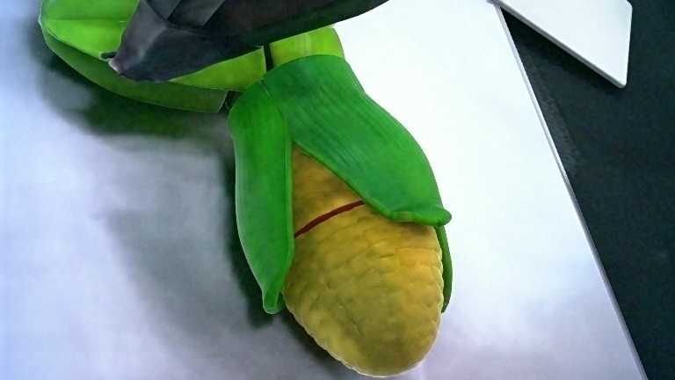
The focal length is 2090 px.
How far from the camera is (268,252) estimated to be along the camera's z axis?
0.468 metres

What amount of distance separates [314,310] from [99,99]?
0.079m

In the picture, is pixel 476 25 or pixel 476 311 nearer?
pixel 476 311

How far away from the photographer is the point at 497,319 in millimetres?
526

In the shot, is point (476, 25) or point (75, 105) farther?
point (476, 25)

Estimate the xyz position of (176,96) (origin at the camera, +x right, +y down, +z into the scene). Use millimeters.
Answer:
(-39, -23, 512)

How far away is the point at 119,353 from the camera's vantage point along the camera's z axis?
45.6 centimetres

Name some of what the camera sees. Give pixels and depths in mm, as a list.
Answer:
- corn (272, 228): 468 mm

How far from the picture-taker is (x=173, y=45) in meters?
0.446

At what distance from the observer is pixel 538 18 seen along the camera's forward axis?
2.034 feet

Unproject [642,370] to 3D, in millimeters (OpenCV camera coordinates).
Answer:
(79, 47, 541)

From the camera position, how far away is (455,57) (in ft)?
1.930

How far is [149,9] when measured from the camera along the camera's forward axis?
443mm

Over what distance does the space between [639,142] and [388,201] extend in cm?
17.1

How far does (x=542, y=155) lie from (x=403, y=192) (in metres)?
0.119

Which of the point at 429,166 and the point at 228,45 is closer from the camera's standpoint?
the point at 228,45

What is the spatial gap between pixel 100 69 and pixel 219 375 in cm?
8.3

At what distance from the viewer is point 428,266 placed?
1.547 feet
